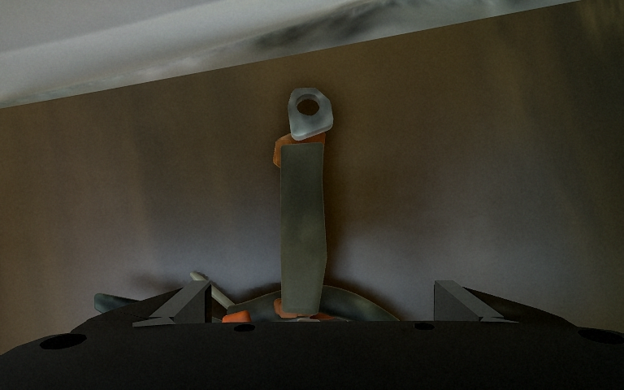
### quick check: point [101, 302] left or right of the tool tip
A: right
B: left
B

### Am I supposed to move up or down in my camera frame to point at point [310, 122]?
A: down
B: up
B

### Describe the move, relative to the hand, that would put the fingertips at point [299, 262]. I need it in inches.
left: 0 inches / up: 0 inches / forward: 2 inches

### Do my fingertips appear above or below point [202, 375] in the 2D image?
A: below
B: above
B

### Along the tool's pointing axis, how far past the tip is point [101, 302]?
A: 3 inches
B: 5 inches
A

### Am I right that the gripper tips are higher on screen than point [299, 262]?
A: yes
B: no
B

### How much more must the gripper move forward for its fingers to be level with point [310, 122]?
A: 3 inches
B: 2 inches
A

